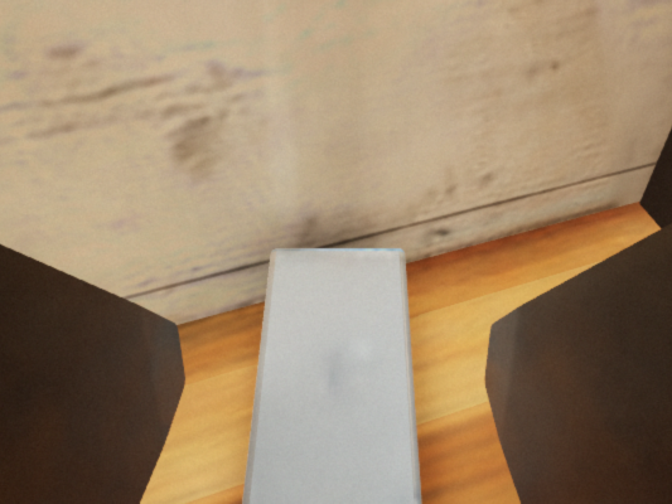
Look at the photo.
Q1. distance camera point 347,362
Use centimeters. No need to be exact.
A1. 13cm.

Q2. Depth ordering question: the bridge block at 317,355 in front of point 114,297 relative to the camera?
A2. No.

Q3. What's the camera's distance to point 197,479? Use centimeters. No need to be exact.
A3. 14cm.

